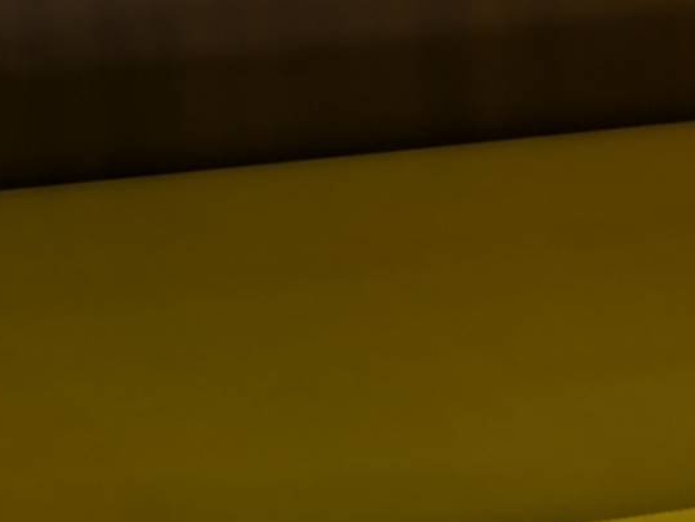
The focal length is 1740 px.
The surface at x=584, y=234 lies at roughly 100 mm from the camera.
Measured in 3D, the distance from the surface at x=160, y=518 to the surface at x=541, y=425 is 18 mm.
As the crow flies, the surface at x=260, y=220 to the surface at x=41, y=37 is 20 mm.
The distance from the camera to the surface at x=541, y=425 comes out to 73 mm.
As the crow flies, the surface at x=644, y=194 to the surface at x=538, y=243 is 12 mm.
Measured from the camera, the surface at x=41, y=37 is 112 mm away.
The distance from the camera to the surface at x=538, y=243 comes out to 99 mm.
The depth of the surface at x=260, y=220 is 104 mm.
